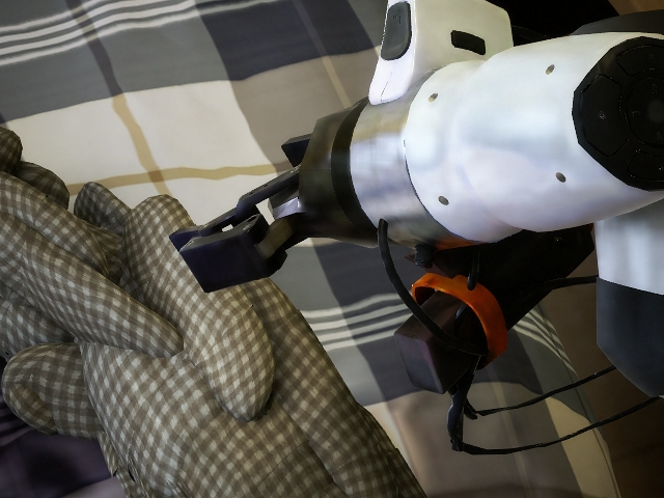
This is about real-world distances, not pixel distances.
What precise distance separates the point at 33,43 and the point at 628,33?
0.708 meters

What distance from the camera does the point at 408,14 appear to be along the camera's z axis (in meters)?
1.179

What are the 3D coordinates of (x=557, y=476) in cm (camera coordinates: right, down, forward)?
(14.3, 14.4, 153.3)

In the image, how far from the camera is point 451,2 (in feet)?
3.914

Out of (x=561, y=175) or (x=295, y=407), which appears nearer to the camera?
(x=561, y=175)

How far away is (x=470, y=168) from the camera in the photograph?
43.39 inches

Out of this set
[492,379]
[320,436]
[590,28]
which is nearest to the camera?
[590,28]

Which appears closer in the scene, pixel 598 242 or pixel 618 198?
pixel 618 198

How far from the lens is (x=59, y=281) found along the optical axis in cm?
142.6

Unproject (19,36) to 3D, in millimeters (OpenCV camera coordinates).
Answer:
(-219, -148, 1690)

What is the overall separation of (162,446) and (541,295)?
0.862ft

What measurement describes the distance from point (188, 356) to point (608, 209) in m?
0.394

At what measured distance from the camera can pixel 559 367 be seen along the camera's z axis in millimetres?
1617

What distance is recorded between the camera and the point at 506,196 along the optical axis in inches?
43.09

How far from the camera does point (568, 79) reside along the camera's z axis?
41.58 inches

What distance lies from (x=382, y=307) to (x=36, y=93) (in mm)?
289

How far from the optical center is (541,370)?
5.209 feet

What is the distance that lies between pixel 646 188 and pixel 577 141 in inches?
1.48

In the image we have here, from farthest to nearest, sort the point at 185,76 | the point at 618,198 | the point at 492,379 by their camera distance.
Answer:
1. the point at 185,76
2. the point at 492,379
3. the point at 618,198

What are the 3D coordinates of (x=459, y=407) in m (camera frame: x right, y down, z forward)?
(0.064, 0.080, 1.220)

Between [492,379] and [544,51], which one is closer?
[544,51]

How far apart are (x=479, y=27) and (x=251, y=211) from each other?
0.525 ft

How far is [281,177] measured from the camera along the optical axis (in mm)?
1259
